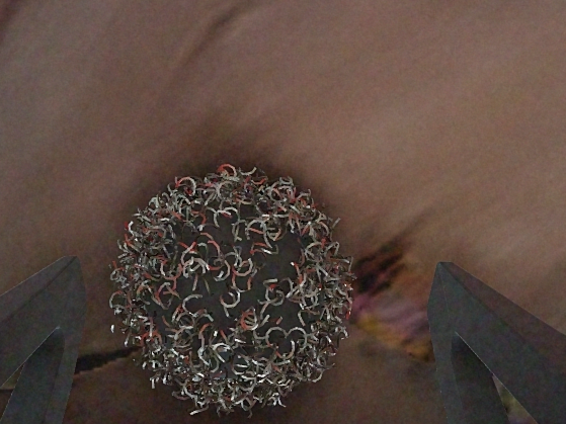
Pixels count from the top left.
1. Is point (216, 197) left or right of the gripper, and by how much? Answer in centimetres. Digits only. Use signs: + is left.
0.9
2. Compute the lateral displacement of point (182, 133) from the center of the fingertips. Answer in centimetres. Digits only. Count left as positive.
1.9
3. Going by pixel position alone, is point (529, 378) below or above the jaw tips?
below
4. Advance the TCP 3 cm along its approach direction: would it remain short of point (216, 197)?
nope
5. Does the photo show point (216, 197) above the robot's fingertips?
yep
